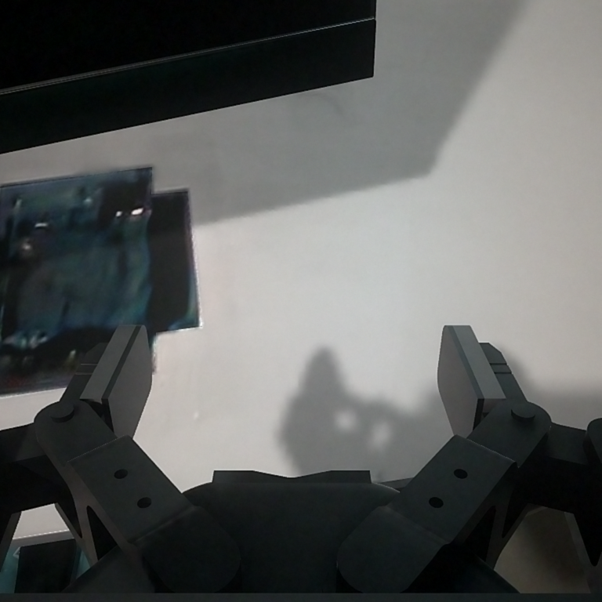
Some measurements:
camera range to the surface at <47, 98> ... 226 mm.
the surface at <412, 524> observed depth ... 98 mm.
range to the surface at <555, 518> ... 1019 mm.
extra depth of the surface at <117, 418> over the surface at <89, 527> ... 31 mm.
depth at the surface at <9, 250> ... 388 mm.
